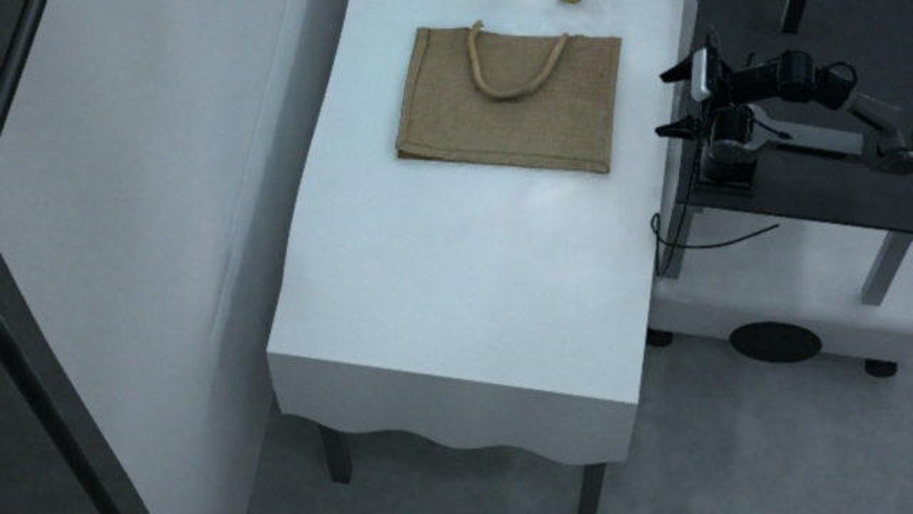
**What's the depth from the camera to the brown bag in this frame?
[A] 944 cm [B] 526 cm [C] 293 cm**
C

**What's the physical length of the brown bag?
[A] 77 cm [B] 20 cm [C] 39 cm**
C

